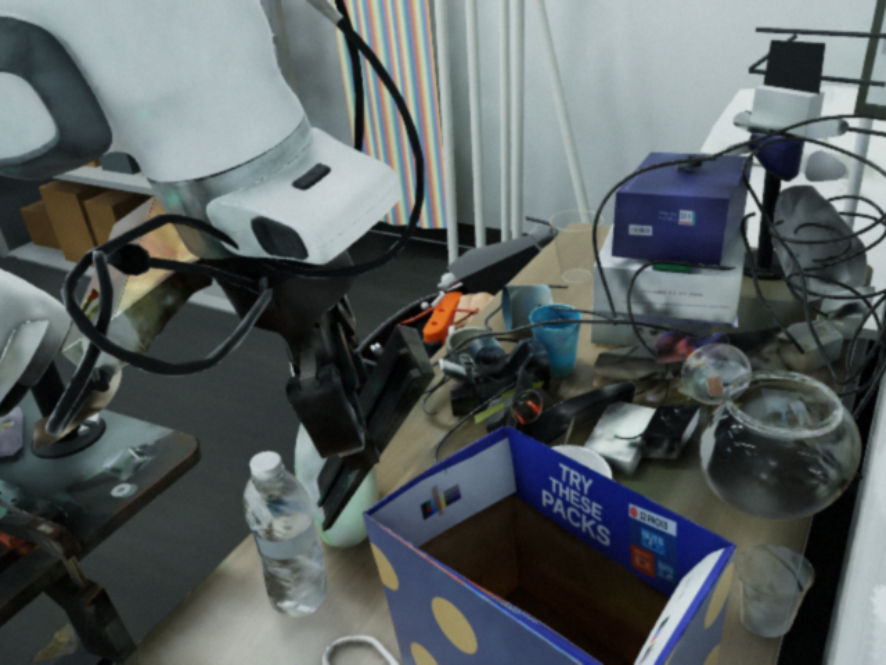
The plastic water bottle at (302, 552) lies at a distance from the clear cup at (771, 583) of about 0.484 meters.
Side to side, the width of the plastic water bottle at (302, 552) is about 0.064 meters.
Physically, the clear cup at (771, 583) is about 0.090 meters in length.
